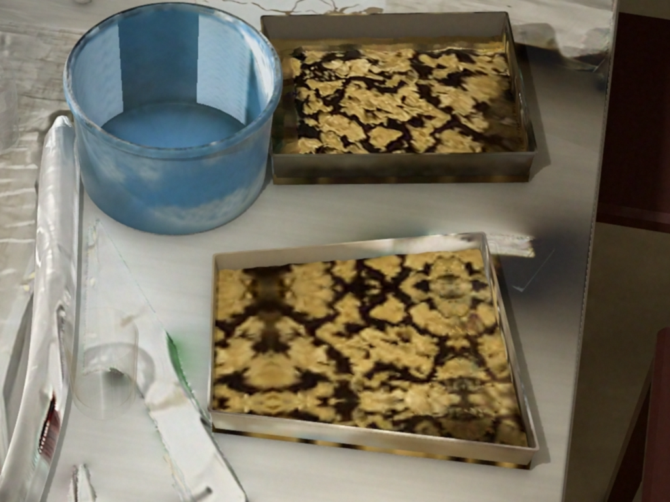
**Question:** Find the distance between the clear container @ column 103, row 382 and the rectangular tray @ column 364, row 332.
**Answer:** distance from the clear container @ column 103, row 382 to the rectangular tray @ column 364, row 332 is roughly 0.31 m

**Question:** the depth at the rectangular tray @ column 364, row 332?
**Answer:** The image puts the rectangular tray @ column 364, row 332 at a depth of 2.33 m.

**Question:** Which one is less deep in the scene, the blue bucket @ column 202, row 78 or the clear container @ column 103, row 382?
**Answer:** Looking at the blue bucket @ column 202, row 78 and the clear container @ column 103, row 382, what sits nearer the lens is the clear container.

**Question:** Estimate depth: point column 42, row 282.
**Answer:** Relative to the camera, point column 42, row 282 sits at a depth of 2.33 m.

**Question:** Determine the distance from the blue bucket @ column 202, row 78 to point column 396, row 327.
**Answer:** Straight-line distance, the blue bucket @ column 202, row 78 to point column 396, row 327: 0.43 m.

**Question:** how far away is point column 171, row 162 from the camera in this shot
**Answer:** Seen from the camera, point column 171, row 162 lies at a depth of 2.33 m.

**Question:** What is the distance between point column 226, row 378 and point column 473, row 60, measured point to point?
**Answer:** The distance of point column 226, row 378 from point column 473, row 60 is about 0.60 m.

